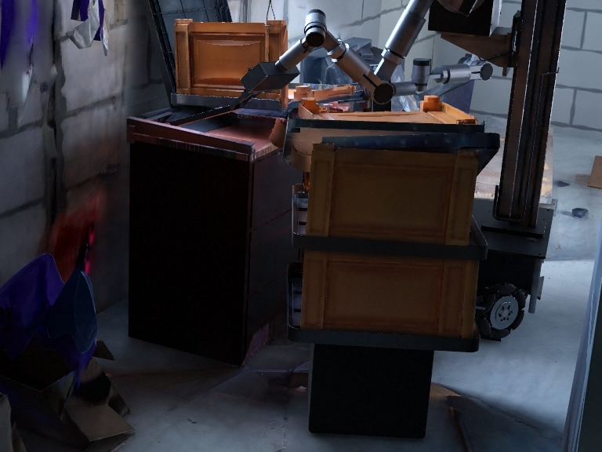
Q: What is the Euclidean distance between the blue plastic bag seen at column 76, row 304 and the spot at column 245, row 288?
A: 0.64 m
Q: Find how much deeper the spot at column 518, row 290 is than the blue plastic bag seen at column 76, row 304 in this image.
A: 0.83 m
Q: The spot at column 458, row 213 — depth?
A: 2.63 m
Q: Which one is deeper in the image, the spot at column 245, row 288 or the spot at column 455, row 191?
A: the spot at column 245, row 288
